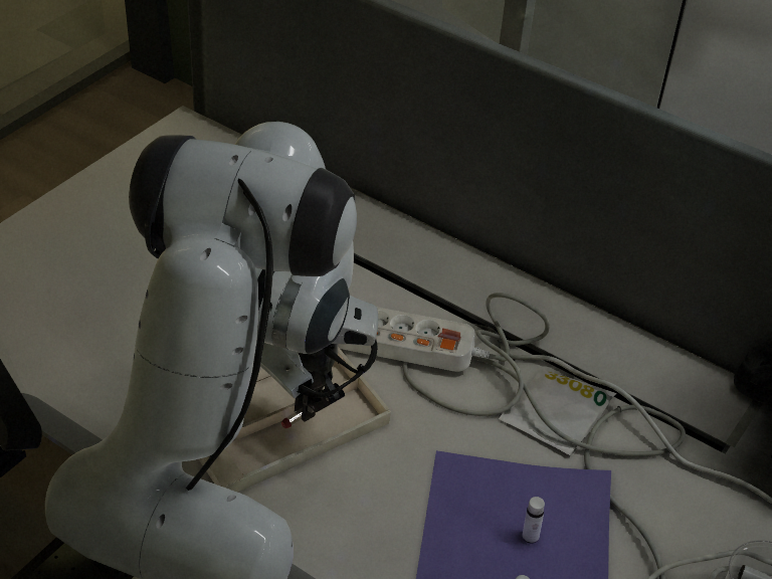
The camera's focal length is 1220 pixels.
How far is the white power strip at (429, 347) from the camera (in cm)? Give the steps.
Actual span ≈ 8.2 cm
Opposite edges: (426, 365), (435, 317)
Span in pixels = √((435 - 426)² + (365 - 317)²) = 49 px
Distance from the camera = focal length · actual span / span in pixels = 1220 · 8.2 / 49 = 204.2 cm
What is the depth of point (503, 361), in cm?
192.9
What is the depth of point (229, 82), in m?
2.312
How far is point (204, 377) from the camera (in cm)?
108.4
